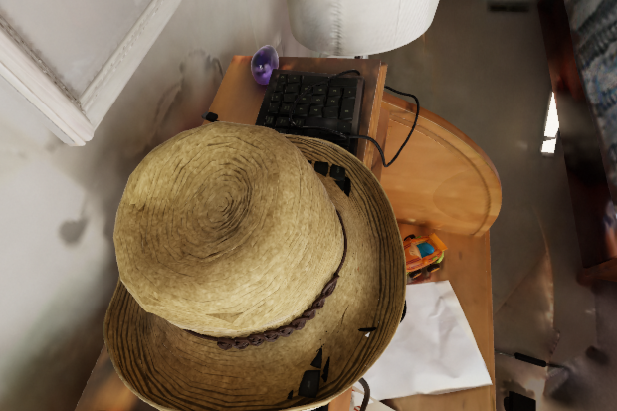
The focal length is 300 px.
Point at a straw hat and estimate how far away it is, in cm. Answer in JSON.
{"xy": [200, 249], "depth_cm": 19.3}
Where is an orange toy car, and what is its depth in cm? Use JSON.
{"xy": [424, 256], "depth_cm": 67.3}
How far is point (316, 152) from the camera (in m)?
0.339
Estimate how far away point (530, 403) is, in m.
1.039
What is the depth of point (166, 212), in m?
0.226
